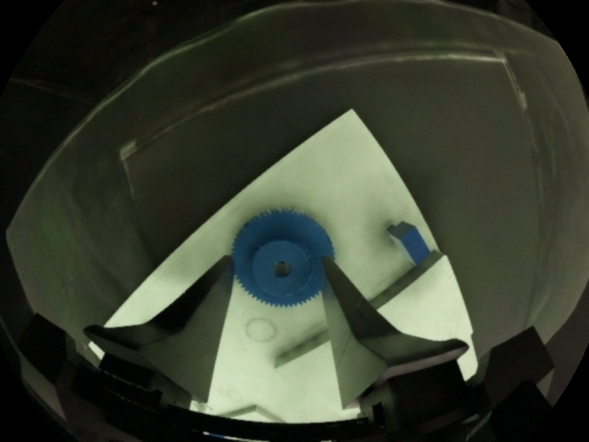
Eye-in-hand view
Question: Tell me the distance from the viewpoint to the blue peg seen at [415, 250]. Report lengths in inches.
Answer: Looks like 4.3in.

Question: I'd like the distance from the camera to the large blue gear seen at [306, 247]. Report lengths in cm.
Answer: Roughly 12.5cm.

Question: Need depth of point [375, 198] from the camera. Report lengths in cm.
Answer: About 13.0cm.

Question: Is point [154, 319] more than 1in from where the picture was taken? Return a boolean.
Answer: True

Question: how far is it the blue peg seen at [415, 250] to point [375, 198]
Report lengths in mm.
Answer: I get 41mm.

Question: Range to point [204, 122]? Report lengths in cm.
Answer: It's roughly 12.8cm from the lens.

